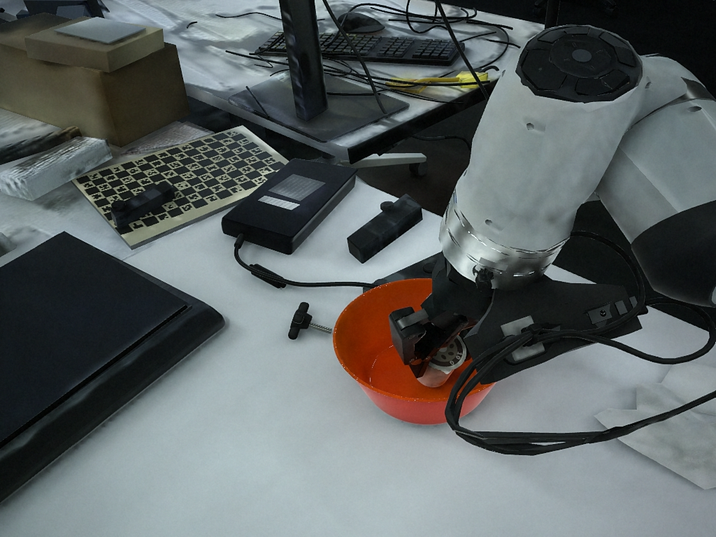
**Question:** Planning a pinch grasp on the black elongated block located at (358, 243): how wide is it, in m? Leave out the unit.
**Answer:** 0.042

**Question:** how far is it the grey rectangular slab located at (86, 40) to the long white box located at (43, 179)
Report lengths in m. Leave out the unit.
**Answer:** 0.252

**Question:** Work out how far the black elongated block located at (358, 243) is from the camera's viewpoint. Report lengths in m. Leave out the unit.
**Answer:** 0.898

